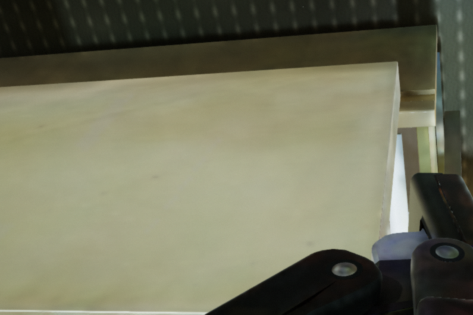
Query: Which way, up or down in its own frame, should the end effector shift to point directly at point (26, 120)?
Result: down
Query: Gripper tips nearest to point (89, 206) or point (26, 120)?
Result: point (89, 206)
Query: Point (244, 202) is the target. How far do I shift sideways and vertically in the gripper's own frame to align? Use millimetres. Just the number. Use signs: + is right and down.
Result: -52, 34
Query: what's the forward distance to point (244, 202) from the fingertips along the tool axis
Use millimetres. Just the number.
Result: 80
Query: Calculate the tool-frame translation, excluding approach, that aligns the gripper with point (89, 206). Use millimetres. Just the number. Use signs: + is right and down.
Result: -111, 42
